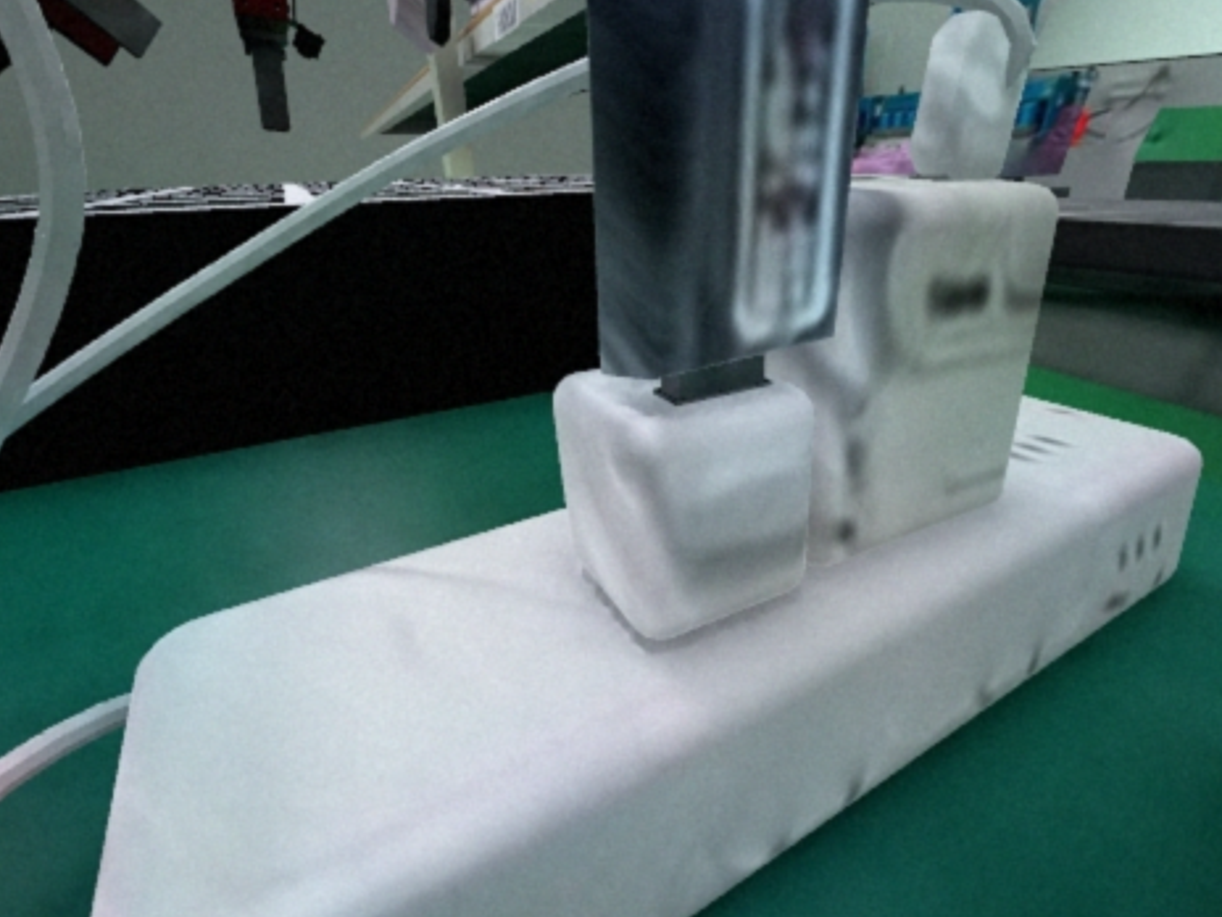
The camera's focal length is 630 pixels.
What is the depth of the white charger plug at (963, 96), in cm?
9.1
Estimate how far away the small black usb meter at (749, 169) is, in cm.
6.4
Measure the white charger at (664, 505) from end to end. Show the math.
True size ≈ 3.2 cm
Edges: (566, 502), (808, 510)
Apparent size = √((808 - 566)² + (510 - 502)²) = 242 px
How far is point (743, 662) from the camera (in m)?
0.076
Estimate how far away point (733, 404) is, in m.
0.071
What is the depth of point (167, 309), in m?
0.111
